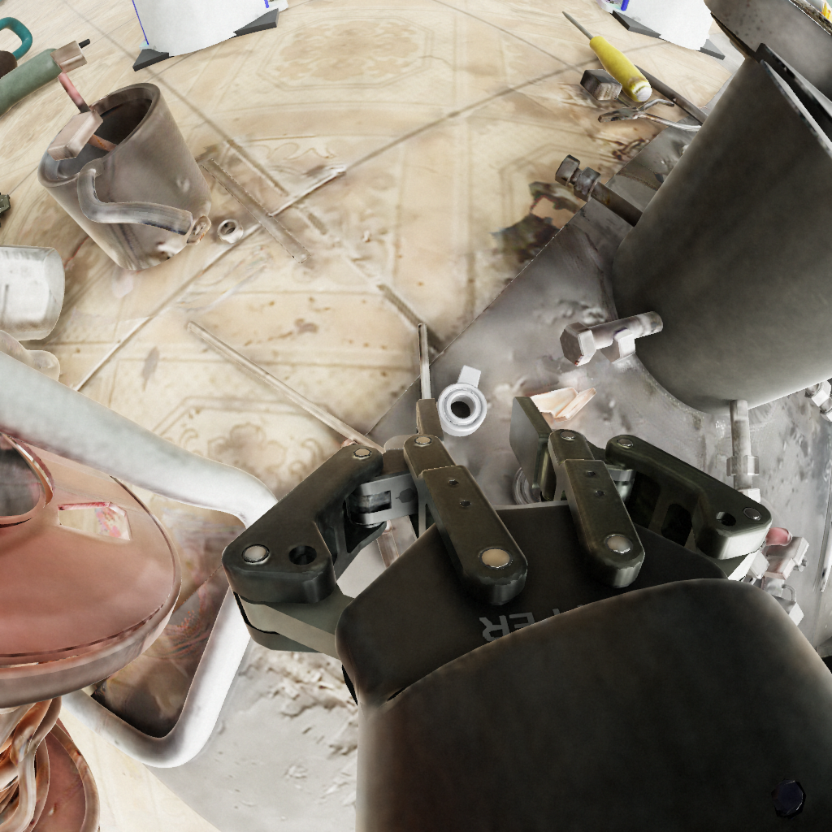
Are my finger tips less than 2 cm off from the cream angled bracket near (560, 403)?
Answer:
No
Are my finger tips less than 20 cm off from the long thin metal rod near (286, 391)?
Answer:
Yes
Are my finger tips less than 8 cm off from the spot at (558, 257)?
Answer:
No
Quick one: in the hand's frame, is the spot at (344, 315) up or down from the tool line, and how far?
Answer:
3.1 cm up
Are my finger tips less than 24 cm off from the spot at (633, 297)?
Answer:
Yes
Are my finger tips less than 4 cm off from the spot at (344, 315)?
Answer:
No
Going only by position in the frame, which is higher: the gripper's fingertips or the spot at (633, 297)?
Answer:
The spot at (633, 297)
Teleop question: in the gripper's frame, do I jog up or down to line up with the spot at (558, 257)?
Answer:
Up
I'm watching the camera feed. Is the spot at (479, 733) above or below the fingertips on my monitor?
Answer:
Below
